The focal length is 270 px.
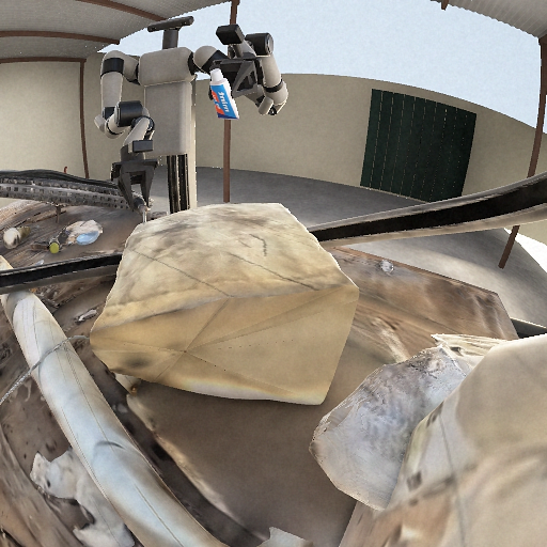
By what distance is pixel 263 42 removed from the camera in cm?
45.2

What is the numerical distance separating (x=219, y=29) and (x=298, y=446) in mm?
612

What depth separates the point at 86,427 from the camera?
14.0 centimetres

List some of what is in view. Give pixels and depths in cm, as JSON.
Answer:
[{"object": "white wrapped pipe", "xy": [153, 505], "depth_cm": 10.4}, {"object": "bicycle wheel", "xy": [58, 190], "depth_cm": 42.2}, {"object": "beige boxy block", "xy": [212, 311], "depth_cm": 15.8}, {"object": "black bicycle tire", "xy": [41, 174], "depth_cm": 39.0}]

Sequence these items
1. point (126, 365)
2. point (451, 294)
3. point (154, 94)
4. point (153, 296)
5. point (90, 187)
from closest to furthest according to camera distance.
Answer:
point (153, 296), point (126, 365), point (451, 294), point (90, 187), point (154, 94)

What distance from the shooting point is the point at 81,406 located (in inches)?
6.06

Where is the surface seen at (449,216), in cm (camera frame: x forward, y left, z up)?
(24.4, -19.1, 6.2)

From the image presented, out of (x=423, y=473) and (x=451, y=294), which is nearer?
(x=423, y=473)

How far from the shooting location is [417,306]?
0.377 m

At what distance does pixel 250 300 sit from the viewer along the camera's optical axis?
0.512ft

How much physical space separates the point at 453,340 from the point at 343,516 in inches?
6.95

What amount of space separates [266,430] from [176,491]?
0.096 m

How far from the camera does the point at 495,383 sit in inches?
2.79

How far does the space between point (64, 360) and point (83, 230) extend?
0.555 metres

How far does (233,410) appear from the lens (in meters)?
0.224

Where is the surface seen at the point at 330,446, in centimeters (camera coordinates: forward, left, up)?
(12.8, -3.2, -9.7)

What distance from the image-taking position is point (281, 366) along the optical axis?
202mm

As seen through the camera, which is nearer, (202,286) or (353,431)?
(353,431)
